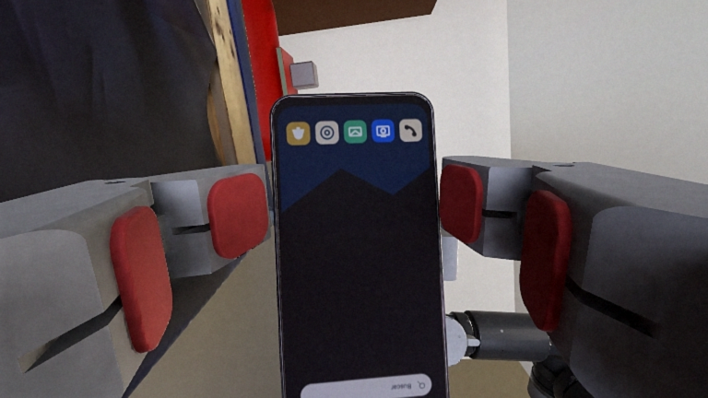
From where the picture was taken, the spot at pixel (44, 121) is about 19 cm away.
From where the picture was taken, the spot at pixel (244, 41) is about 49 cm away.
From where the picture was taken, the spot at pixel (425, 192) is about 14 cm away.
From where the picture was taken, the spot at pixel (103, 85) is about 24 cm away.
From where the picture was taken, the spot at pixel (172, 315) is about 28 cm away.
